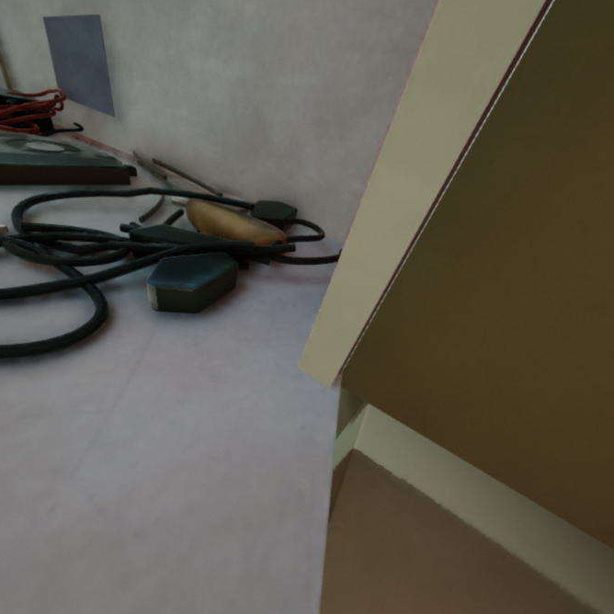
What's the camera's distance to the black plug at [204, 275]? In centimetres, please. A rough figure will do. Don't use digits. ten centimetres
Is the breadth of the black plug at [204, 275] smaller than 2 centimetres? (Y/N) N
